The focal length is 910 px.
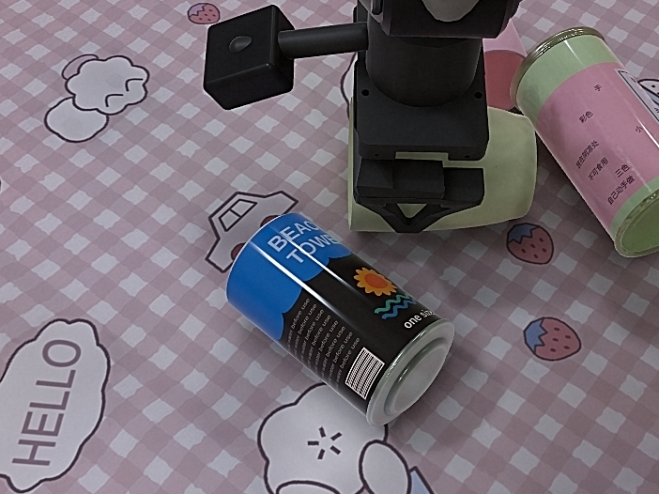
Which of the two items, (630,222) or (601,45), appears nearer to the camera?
(630,222)

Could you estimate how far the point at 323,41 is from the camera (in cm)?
45.2

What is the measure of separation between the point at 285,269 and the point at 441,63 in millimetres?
134

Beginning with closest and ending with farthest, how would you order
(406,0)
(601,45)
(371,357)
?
(406,0) < (371,357) < (601,45)

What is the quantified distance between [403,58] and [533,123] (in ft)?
0.583

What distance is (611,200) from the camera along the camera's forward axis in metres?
0.519

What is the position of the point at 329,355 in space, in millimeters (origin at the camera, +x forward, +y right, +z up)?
(465, 0, -55)

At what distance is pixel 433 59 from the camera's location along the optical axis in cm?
42.6

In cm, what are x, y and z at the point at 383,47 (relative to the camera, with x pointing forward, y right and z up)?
(43.3, 2.5, 9.4)

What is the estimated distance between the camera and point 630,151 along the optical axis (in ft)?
1.690

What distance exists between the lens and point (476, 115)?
1.495 feet

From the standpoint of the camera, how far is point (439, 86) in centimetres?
44.4

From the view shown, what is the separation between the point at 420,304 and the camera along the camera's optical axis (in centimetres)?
47.5

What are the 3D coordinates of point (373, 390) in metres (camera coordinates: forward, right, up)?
(0.452, 0.022, -0.071)

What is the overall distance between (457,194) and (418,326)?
7.1cm

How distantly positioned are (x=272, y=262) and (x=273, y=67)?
10.2cm

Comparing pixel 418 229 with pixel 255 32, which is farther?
pixel 418 229

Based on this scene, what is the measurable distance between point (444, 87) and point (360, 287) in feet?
0.358

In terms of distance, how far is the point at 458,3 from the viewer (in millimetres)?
344

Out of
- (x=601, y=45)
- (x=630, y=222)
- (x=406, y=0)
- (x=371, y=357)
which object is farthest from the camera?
(x=601, y=45)

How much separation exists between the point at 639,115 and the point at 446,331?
0.178 m

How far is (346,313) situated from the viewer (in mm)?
463

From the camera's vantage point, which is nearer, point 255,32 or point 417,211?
point 255,32
